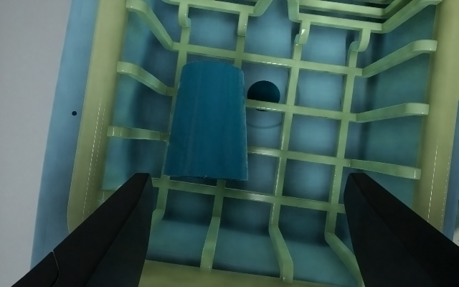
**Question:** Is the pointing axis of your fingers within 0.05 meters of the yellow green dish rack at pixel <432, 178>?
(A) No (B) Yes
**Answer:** A

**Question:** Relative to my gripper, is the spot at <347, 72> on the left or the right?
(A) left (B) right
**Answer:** B

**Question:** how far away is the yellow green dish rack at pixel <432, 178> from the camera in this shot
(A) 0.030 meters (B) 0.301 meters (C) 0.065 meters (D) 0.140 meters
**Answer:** D

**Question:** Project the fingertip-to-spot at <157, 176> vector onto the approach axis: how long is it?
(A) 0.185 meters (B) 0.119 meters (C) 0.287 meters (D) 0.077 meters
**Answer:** D

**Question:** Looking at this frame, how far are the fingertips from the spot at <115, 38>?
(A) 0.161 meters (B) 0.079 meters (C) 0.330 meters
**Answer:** B

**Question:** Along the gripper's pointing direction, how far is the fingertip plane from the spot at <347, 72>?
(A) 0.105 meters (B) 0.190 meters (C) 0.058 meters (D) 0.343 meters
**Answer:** A

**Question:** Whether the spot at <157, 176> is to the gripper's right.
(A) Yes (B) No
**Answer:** B

